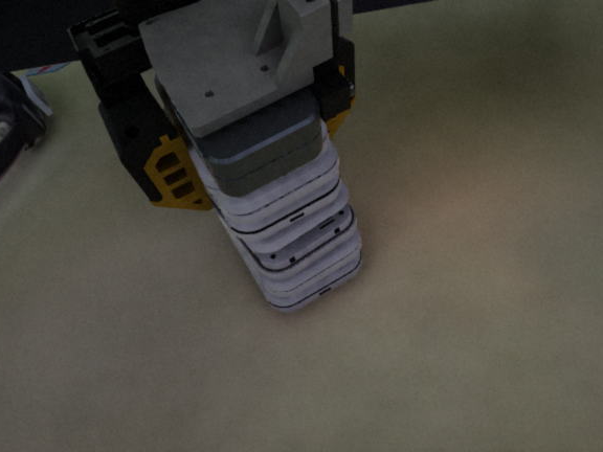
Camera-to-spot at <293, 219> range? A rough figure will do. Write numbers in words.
Twenty-six centimetres
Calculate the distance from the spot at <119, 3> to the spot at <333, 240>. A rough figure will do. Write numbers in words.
Fifteen centimetres
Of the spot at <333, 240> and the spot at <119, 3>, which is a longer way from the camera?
The spot at <333, 240>
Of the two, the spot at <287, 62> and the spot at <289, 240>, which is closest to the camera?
The spot at <287, 62>
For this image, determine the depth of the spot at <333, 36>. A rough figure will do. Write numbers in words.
Twenty-four centimetres
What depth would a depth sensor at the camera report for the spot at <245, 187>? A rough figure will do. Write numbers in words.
Nineteen centimetres
